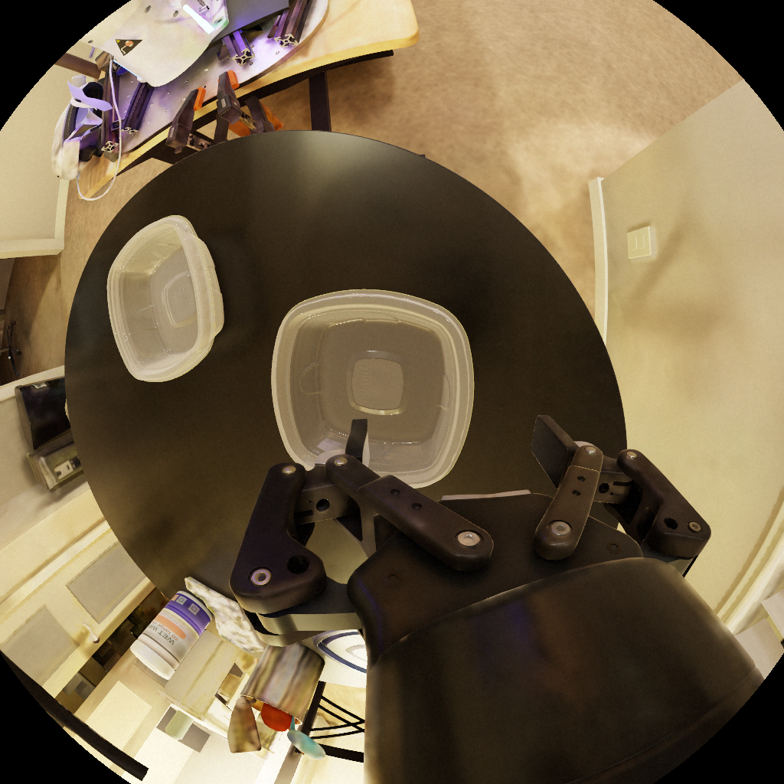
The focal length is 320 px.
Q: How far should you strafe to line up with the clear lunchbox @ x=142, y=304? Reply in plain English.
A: Estimate: 35.6 cm to the left.
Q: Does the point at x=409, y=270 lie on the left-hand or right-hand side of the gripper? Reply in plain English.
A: My answer: left.
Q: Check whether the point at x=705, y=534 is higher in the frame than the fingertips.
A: No.
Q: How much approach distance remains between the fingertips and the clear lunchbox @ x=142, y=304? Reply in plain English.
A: 19.1 cm or so.
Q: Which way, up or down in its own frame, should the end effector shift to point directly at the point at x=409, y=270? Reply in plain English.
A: In gripper coordinates, pointing straight at the point at x=409, y=270 requires the gripper to move up.
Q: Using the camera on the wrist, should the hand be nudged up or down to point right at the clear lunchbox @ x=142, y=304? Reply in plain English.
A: Up, in its own frame.
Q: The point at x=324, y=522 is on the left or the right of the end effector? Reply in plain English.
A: Left, that's it.
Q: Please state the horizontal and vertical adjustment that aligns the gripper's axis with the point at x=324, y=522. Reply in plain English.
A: The alignment correction needed for the point at x=324, y=522 in the tool frame is 11.6 cm to the left and 21.1 cm down.
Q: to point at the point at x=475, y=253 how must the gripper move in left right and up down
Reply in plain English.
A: 4.5 cm to the right and 10.2 cm up, then it's aligned.
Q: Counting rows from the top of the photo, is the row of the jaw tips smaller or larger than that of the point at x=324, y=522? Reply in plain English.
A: The row number is smaller for the jaw tips.
